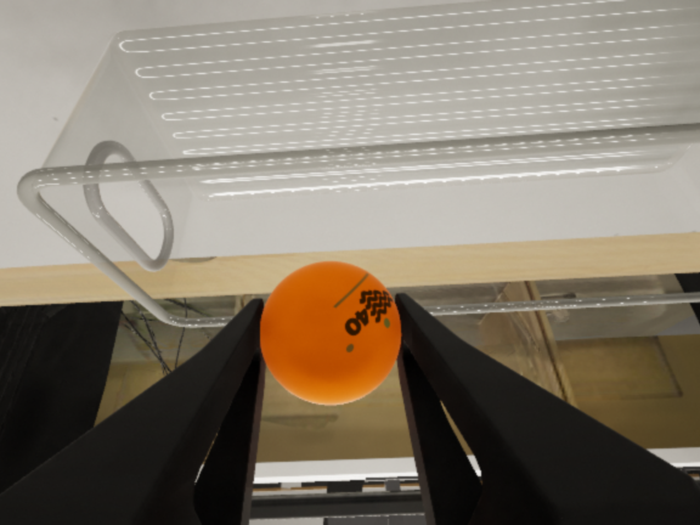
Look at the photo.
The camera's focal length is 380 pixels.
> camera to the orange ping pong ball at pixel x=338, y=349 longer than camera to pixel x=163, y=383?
Yes
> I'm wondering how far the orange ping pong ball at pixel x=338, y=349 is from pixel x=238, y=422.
0.032 m
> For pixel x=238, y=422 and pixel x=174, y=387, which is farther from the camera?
Pixel x=238, y=422
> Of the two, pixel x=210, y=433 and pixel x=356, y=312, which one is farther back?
Pixel x=356, y=312
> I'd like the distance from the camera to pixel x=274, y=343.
0.096 m
